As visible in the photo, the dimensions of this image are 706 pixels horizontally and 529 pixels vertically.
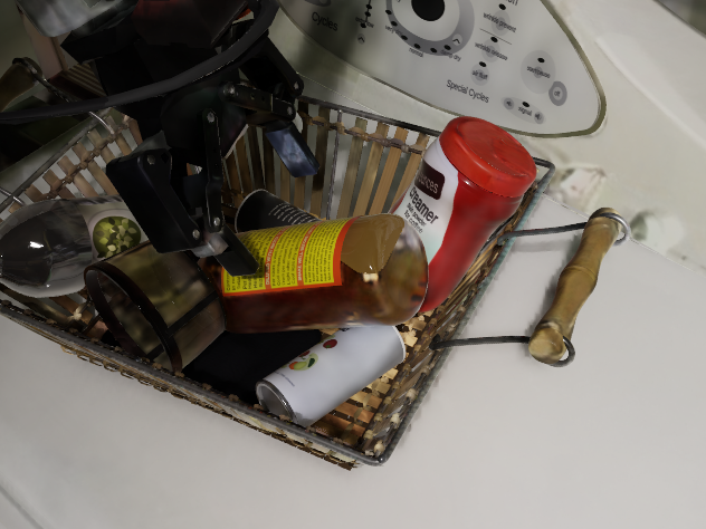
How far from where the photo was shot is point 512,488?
1.853ft

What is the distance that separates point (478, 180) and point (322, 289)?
116 mm

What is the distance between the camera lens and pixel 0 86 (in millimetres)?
669

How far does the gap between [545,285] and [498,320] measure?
0.049 meters

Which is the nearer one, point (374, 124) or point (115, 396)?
point (115, 396)

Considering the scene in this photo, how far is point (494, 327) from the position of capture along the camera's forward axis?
2.136ft

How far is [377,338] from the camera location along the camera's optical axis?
591 millimetres

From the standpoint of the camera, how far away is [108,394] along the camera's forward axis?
2.101 ft

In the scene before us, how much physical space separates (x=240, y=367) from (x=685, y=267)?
0.330 metres

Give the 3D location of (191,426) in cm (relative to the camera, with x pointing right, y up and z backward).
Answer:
(-10.7, -10.8, -61.6)

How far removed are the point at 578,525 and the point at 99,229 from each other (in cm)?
35.1

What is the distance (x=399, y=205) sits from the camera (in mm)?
611

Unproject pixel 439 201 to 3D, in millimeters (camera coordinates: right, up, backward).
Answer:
(54, 40, -579)

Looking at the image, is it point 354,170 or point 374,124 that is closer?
point 354,170

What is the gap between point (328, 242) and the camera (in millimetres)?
561

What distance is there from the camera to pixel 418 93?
2.597 feet

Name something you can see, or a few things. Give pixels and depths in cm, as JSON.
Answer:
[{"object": "slatted basket", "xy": [570, 298], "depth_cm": 48.0}]

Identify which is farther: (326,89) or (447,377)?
(326,89)
